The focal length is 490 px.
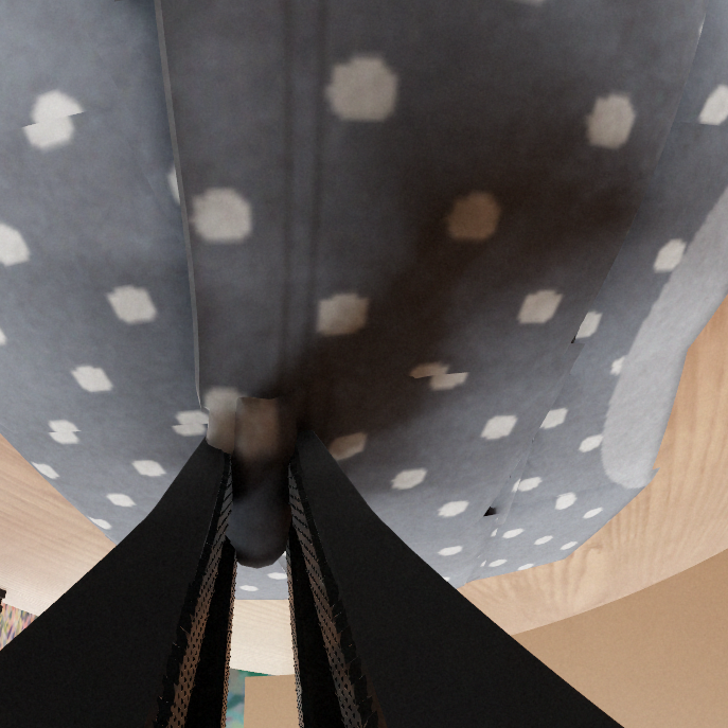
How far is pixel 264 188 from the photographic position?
59 millimetres

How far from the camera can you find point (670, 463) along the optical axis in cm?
18.4

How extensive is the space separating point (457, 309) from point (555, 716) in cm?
6.3

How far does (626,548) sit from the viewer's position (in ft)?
0.891

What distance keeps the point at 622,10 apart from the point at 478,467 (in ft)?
0.343

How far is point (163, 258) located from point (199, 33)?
38 mm

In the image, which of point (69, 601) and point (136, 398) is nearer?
point (69, 601)

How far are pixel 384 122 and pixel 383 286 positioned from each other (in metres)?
0.027

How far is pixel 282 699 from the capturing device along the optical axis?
52.4 cm

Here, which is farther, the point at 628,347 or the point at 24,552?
the point at 24,552

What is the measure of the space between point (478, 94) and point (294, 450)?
0.062 metres

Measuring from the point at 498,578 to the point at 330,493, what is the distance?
239mm

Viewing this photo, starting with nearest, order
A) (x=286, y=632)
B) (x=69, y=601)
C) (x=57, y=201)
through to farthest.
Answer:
1. (x=69, y=601)
2. (x=57, y=201)
3. (x=286, y=632)

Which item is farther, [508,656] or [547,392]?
[547,392]

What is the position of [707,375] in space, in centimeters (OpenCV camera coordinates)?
(11.8, 0.5, 13.8)

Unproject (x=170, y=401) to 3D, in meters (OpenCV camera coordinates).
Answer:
(-0.041, 0.008, 0.099)

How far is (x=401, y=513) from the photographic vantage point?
0.431ft

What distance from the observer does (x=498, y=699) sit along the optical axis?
0.034 m

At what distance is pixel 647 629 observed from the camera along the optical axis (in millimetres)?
388

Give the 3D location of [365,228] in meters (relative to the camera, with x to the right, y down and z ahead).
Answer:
(0.000, -0.019, 0.067)

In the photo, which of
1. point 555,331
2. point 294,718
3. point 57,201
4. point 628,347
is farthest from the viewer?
point 294,718

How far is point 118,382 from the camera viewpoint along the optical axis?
0.093 m

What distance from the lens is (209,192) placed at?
58 mm
